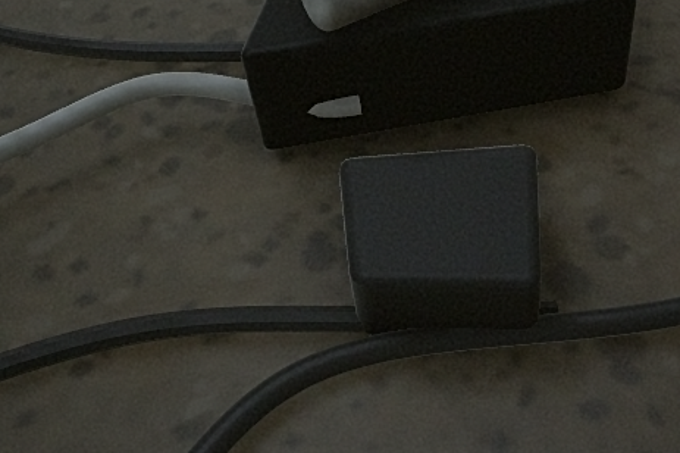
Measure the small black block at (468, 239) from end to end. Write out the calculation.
True span ≈ 4.1 cm
Opposite edges: (346, 248), (540, 235)
Span in the image = √((540 − 346)² + (248 − 235)²) = 194 px
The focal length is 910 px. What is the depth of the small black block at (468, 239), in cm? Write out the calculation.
Distance = focal length × true span ÷ span in the image = 910 × 4.1 ÷ 194 = 19.2 cm
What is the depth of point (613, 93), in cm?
25.6
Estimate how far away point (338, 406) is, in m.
0.192
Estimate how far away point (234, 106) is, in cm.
26.0
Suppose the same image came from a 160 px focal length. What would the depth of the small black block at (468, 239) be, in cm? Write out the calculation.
Distance = focal length × true span ÷ span in the image = 160 × 4.1 ÷ 194 = 3.4 cm
